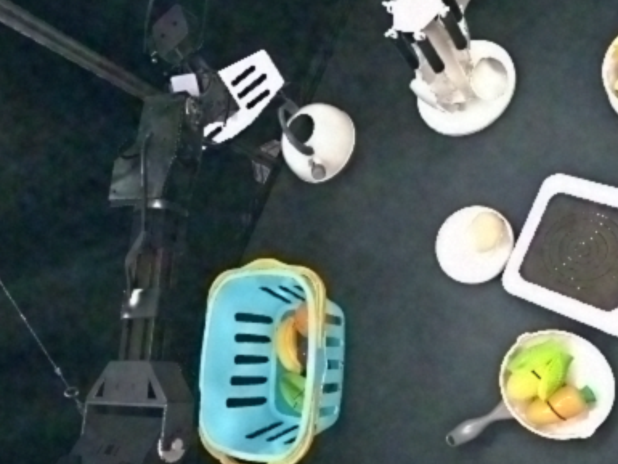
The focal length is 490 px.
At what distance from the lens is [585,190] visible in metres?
0.549

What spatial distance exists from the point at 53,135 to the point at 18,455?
459 millimetres

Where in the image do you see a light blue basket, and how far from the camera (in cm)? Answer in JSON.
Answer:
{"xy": [225, 304], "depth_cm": 71.9}

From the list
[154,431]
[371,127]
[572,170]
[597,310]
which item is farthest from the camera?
[371,127]

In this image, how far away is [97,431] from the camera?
40.3 cm

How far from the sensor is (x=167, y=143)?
0.457m

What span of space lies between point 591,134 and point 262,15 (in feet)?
1.619

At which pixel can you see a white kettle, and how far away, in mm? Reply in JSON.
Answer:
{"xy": [315, 138], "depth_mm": 751}

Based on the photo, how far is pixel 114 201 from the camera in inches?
18.16

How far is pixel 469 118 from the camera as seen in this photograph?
67.8 centimetres

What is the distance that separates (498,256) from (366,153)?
26.9 centimetres

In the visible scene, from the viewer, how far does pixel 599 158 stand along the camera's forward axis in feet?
1.904

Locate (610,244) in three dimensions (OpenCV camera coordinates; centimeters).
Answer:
(33.7, 1.6, 52.0)

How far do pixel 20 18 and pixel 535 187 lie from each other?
23.79 inches

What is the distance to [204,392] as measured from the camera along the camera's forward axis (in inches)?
26.68

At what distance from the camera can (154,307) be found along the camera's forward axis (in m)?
0.412

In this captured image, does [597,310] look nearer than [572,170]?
Yes

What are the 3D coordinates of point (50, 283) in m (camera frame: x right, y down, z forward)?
(-0.333, 0.071, 0.665)

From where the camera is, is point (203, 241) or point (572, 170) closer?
point (572, 170)
